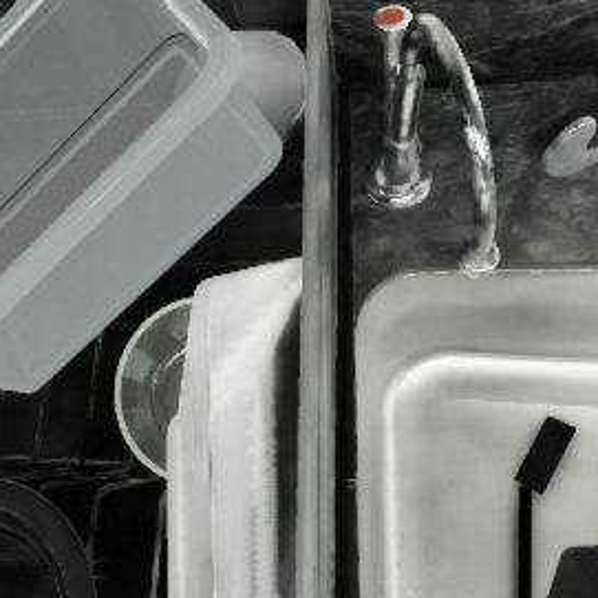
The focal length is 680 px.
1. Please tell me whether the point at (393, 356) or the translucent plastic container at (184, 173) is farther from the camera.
That's the point at (393, 356).
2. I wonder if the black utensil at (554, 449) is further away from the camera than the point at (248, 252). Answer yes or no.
Yes
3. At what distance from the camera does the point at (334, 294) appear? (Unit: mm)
The point at (334, 294) sits about 311mm away.
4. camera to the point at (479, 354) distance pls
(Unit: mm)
About 507mm from the camera.
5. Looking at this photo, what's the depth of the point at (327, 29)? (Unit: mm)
It's about 319mm away.
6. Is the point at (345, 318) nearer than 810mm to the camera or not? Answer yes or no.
Yes
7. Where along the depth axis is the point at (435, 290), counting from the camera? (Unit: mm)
It's about 416mm away.
